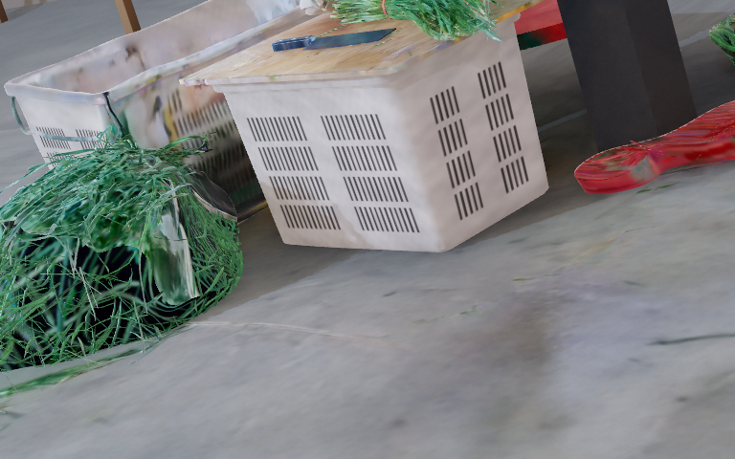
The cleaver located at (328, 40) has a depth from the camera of 3.69 m.
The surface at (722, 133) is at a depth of 3.56 m.
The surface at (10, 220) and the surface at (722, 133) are 1.28 m apart.
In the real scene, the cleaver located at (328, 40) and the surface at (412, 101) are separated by 0.32 m, point to point.
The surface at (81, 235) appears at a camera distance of 3.57 m.
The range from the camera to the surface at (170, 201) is 3.65 m.
